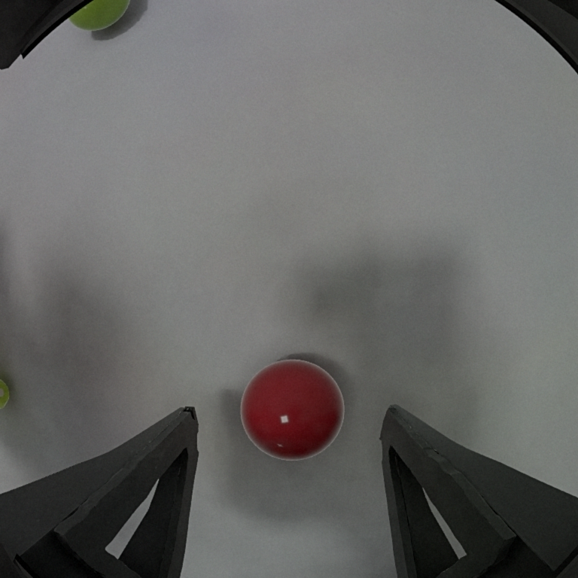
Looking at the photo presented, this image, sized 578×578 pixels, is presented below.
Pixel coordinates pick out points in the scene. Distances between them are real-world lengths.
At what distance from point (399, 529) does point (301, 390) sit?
52mm

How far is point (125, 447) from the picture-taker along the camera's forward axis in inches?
2.29

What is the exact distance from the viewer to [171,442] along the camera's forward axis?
7.0cm

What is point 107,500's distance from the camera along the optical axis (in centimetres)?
3.8

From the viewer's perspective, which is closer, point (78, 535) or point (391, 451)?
point (78, 535)

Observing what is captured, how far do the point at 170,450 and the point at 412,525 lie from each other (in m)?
0.07

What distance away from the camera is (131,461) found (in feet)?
0.17

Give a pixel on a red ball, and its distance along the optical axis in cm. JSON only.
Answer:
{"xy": [286, 418], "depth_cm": 8.1}

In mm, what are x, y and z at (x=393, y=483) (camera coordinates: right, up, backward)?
(31, -58, -73)

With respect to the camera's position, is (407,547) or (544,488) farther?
(407,547)

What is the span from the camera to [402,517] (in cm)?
6.4

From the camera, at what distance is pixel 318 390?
0.286 ft

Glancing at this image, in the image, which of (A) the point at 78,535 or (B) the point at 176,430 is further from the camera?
(B) the point at 176,430

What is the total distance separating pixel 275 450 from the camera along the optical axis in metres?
0.08

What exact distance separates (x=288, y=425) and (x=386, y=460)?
0.03 meters

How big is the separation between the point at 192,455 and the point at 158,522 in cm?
2.6

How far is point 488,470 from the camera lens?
43mm

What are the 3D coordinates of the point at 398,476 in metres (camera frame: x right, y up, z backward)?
(0.033, -0.057, -0.075)
